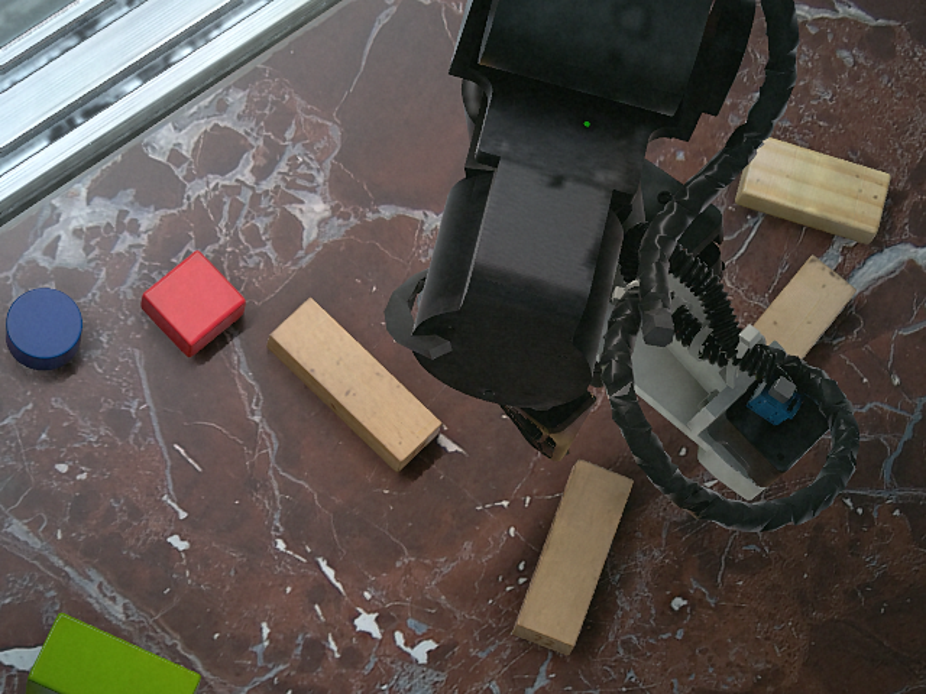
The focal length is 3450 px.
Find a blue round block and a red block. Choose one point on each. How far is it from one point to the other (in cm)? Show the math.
Blue round block: pixel (52, 330), depth ≈ 137.7 cm
Red block: pixel (191, 314), depth ≈ 138.8 cm
Difference in the image plane ≈ 5.5 cm
Depth difference = 138.8 - 137.7 = 1.1 cm
Straight-line distance = √(difference in the image plane² + depth difference²) = √(5.5² + 1.1²) = 5.6 cm
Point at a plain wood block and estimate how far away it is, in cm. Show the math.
Location: (349, 383)
Edges: (286, 319), (420, 449)
Apparent size = √((420 - 286)² + (449 - 319)²) = 187 px
Actual size ≈ 7.6 cm
Depth = focal length · actual size / apparent size = 3450 · 7.6 / 187 = 140.2 cm
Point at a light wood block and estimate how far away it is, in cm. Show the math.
Location: (805, 191)
Edges: (803, 224), (824, 154)
Apparent size = √((824 - 803)² + (224 - 154)²) = 73 px
Actual size ≈ 3.1 cm
Depth = focal length · actual size / apparent size = 3450 · 3.1 / 73 = 146.5 cm
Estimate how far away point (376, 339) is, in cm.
141.2
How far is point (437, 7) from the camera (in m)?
1.467
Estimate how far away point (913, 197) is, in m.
1.470
